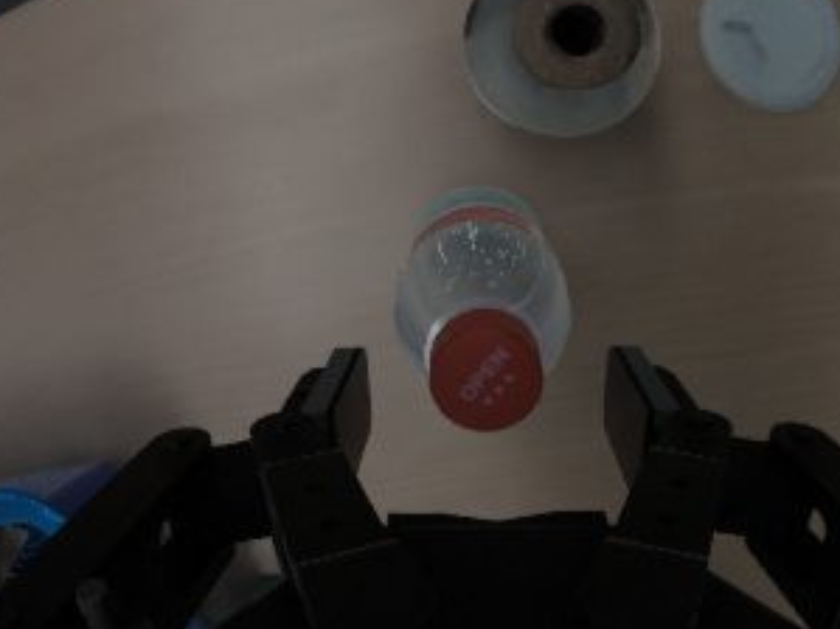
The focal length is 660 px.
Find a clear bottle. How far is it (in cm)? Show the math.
Location: (453, 248)
Edge pixels: (396, 286), (564, 277)
Apparent size = √((564 − 396)² + (286 − 277)²) = 168 px
True size ≈ 5.1 cm
Distance = focal length × true size / apparent size = 660 × 5.1 / 168 = 20.0 cm
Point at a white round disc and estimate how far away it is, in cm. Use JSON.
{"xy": [765, 65], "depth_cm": 26.9}
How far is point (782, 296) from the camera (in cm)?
32.4
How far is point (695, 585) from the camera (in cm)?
6.4
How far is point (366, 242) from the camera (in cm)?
30.4
